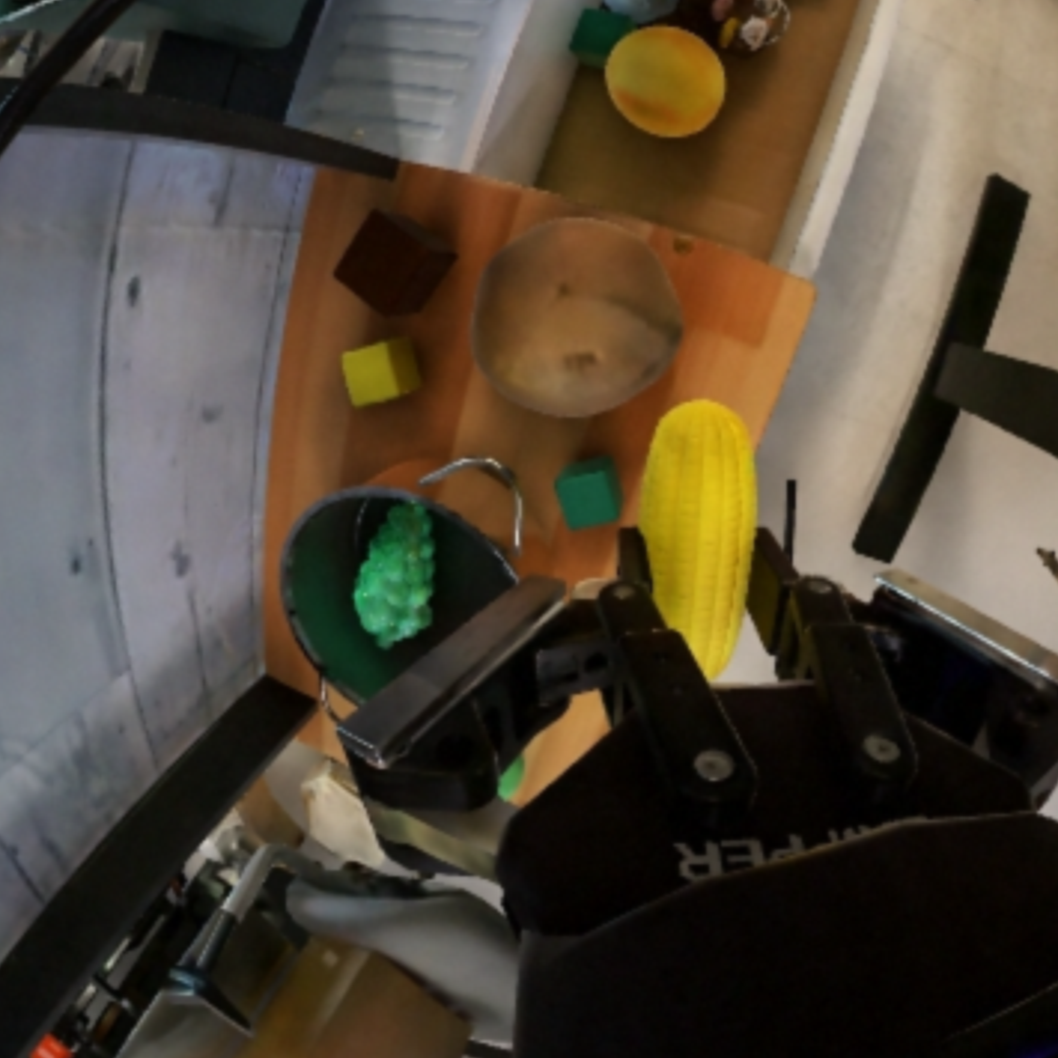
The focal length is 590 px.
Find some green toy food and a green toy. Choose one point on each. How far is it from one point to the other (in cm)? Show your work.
Green toy food: pixel (394, 552), depth ≈ 27.3 cm
Green toy: pixel (582, 490), depth ≈ 25.1 cm
Difference in the image plane ≈ 9.7 cm
Depth difference = 27.3 - 25.1 = 2.2 cm
Distance = √(difference in the image plane² + depth difference²) = √(9.7² + 2.2²) = 9.9 cm
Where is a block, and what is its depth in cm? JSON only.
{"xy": [385, 251], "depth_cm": 21.5}
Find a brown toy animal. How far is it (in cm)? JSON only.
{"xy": [731, 10], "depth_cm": 22.9}
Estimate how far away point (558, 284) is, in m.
0.19
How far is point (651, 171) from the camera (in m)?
0.31
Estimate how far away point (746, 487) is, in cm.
14.9
